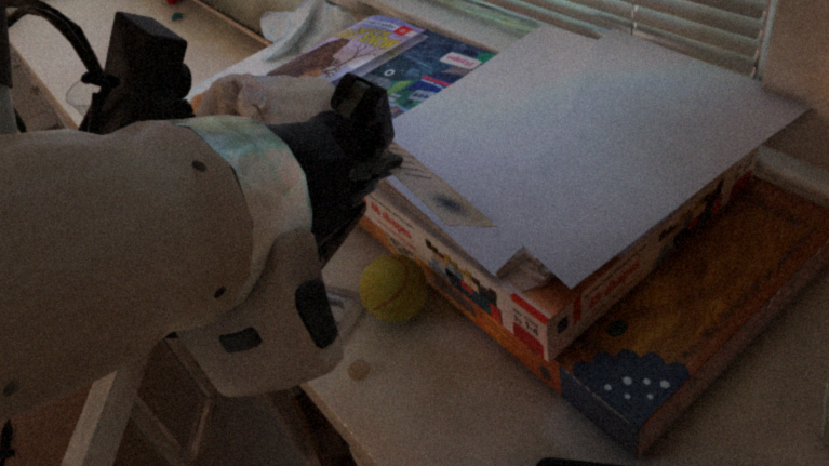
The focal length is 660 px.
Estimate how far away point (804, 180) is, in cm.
57.0
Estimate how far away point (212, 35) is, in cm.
164.0
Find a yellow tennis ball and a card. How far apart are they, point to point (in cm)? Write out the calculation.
Yellow tennis ball: pixel (406, 283), depth ≈ 58.3 cm
Card: pixel (425, 185), depth ≈ 46.0 cm
Gap across the image ≈ 8.5 cm
Depth gap = 58.3 - 46.0 = 12.3 cm
Straight-line distance = √(gap across the image² + depth gap²) = √(8.5² + 12.3²) = 15.0 cm
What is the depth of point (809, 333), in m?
0.53
